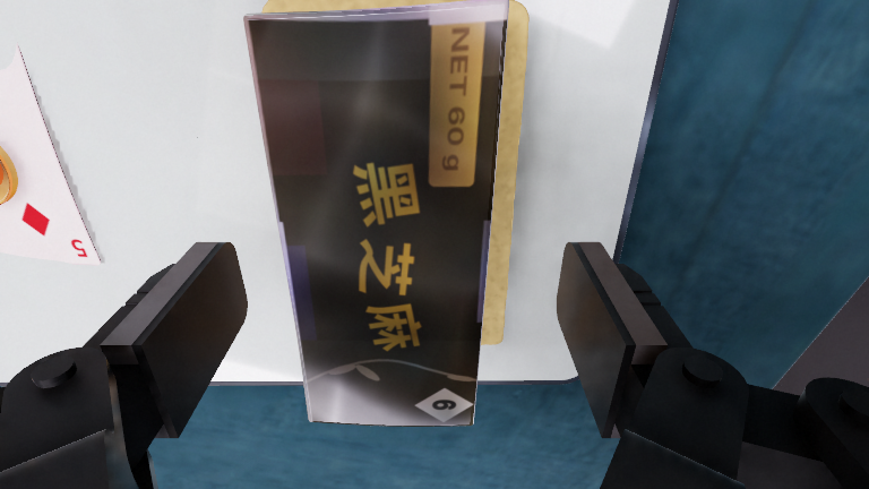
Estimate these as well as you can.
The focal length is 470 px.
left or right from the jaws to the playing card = left
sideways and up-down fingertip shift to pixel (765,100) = 12.0 centimeters right, 2.7 centimeters up
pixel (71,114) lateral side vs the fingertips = left
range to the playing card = 17.1 centimeters
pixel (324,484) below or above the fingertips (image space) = below
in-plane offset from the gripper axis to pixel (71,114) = 11.0 centimeters left, 2.4 centimeters up
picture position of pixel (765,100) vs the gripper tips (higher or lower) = higher
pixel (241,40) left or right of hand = left
